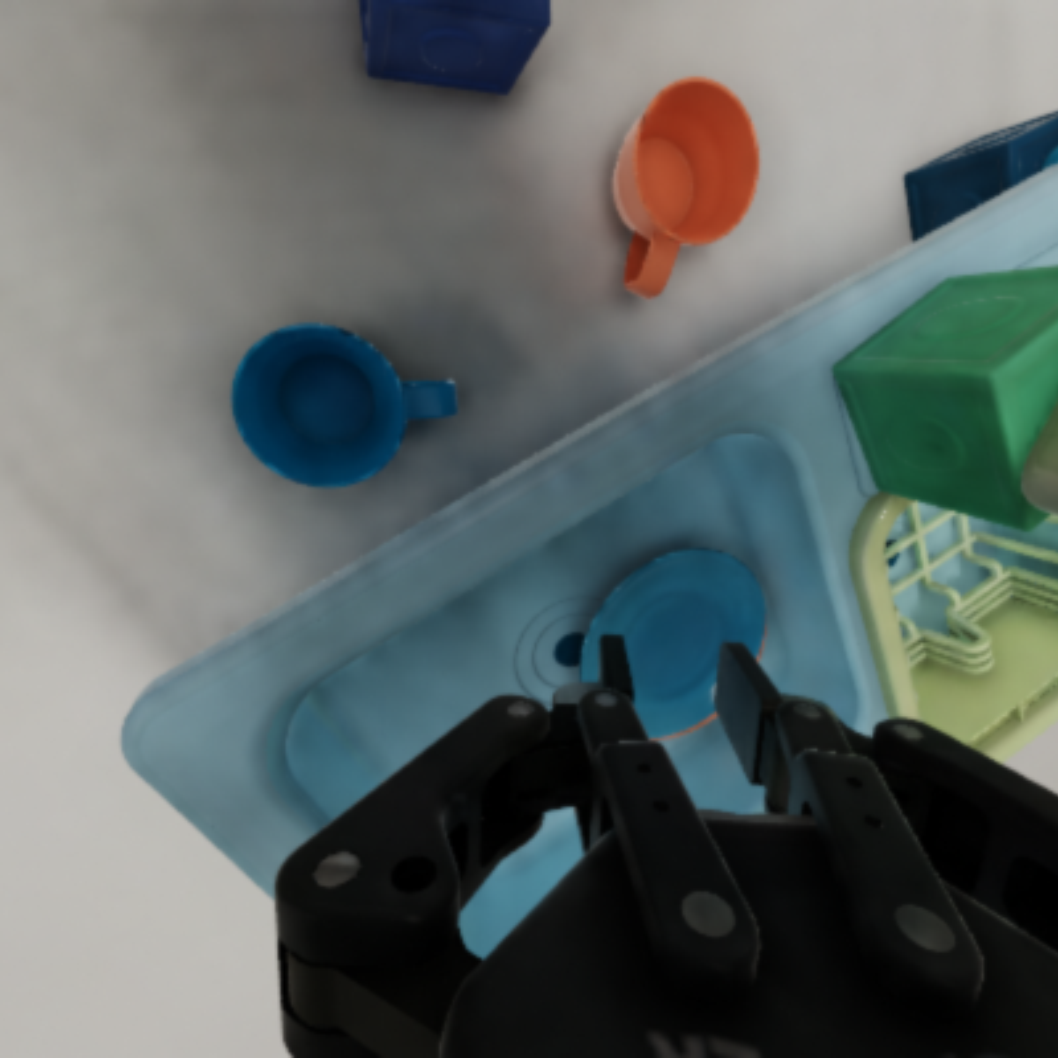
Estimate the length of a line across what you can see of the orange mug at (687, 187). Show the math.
Real size: about 5.8 cm
Opposite edges: (613, 187), (755, 187)
Size in pixels = 755 - 613 = 142 px
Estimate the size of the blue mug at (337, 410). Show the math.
Real size: about 5.5 cm
Opposite edges: (302, 483), (370, 344)
Size in pixels = sqrt((370 - 302)^2 + (483 - 344)^2) = 155 px
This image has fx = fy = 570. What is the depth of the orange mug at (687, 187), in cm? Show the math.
Distance = focal length * real size / size in pixels = 570 * 5.8 / 142 = 23.3 cm
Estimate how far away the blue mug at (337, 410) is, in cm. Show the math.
Distance = focal length * real size / size in pixels = 570 * 5.5 / 155 = 20.2 cm
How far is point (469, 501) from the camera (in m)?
0.168
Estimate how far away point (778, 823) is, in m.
0.091
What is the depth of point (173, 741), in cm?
15.4
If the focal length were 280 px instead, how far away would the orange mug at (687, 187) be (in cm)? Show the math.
Distance = focal length * real size / size in pixels = 280 * 5.8 / 142 = 11.4 cm
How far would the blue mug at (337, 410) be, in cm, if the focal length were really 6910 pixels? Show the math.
Distance = focal length * real size / size in pixels = 6910 * 5.5 / 155 = 245.2 cm
